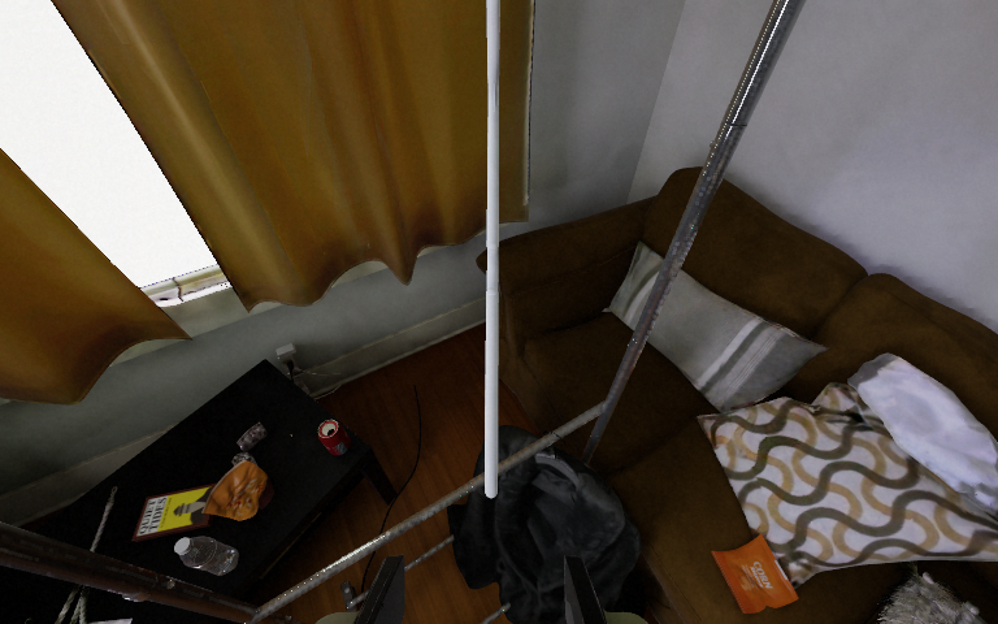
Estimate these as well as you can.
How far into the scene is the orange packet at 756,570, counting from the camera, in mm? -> 961 millimeters
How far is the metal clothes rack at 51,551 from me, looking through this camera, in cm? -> 33.0 centimeters
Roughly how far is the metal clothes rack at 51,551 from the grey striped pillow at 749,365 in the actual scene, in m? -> 1.407 meters
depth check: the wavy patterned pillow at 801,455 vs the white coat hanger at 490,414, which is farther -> the wavy patterned pillow
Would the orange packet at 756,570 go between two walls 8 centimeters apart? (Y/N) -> N
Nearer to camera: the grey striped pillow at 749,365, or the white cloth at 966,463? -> the white cloth
